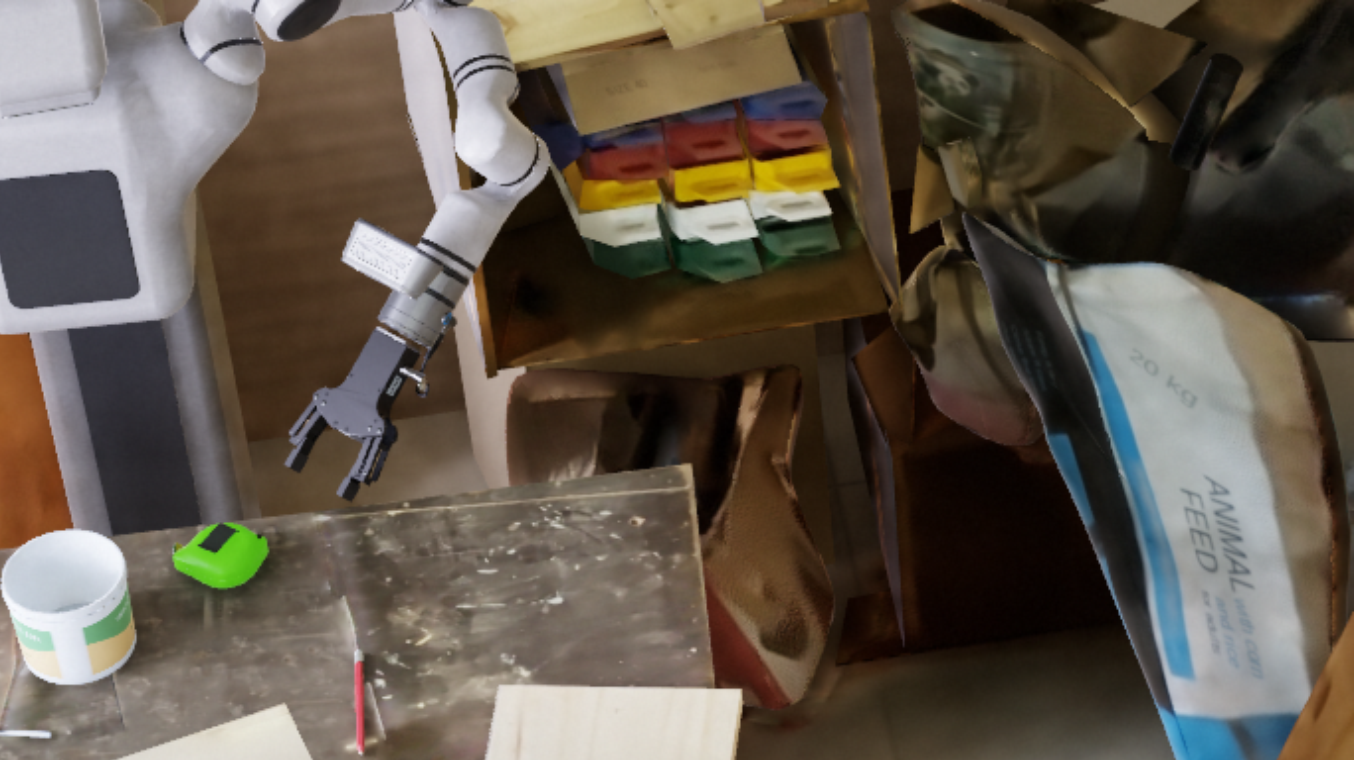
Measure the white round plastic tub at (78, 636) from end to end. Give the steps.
Physical span ≈ 13.9 cm
Edges: (57, 530), (78, 684)
Span in the image = √((78 − 57)² + (684 − 530)²) = 155 px
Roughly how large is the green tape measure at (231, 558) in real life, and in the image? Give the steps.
Physical span ≈ 6.6 cm
Edges: (192, 539), (257, 571)
Span in the image = √((257 − 192)² + (571 − 539)²) = 72 px
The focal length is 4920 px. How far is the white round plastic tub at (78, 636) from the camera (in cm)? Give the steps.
Depth = focal length × physical span ÷ span in the image = 4920 × 13.9 ÷ 155 = 441.2 cm
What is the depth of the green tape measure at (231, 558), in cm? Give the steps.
Depth = focal length × physical span ÷ span in the image = 4920 × 6.6 ÷ 72 = 451.0 cm
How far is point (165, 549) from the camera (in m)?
4.47
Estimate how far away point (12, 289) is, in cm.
443.9
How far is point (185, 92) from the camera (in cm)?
432.9
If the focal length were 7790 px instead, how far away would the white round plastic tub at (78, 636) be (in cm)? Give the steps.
Depth = focal length × physical span ÷ span in the image = 7790 × 13.9 ÷ 155 = 698.6 cm
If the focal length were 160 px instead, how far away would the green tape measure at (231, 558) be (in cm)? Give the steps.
Depth = focal length × physical span ÷ span in the image = 160 × 6.6 ÷ 72 = 14.7 cm
